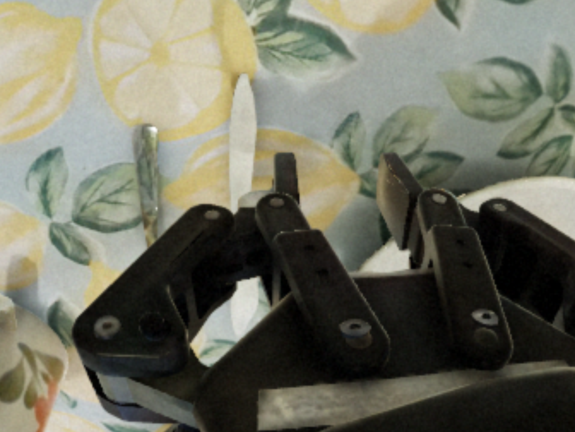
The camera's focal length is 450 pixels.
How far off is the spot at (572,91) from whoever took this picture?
0.199 meters.
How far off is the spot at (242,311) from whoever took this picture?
0.256 meters.
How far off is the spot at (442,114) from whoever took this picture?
0.202 meters.
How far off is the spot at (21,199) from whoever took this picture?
0.211 meters.
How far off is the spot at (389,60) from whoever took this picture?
0.187 meters.
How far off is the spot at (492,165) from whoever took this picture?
0.218 meters.
